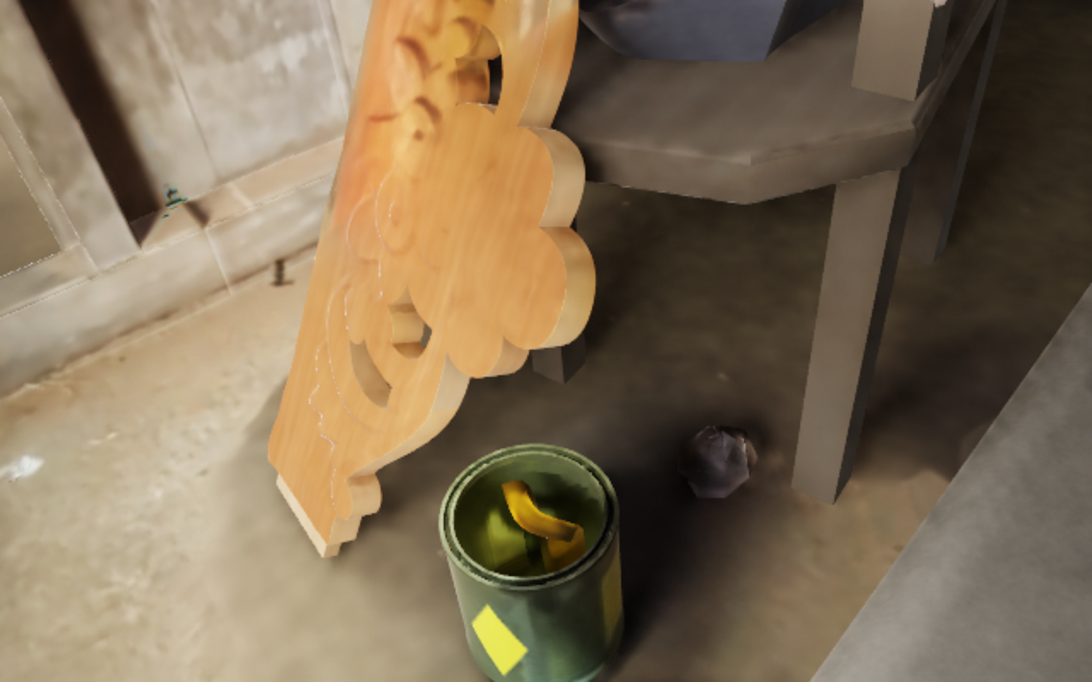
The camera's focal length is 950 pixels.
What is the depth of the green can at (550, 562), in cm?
58.5
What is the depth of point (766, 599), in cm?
66.6
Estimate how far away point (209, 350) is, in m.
0.914
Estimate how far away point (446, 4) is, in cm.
52.4
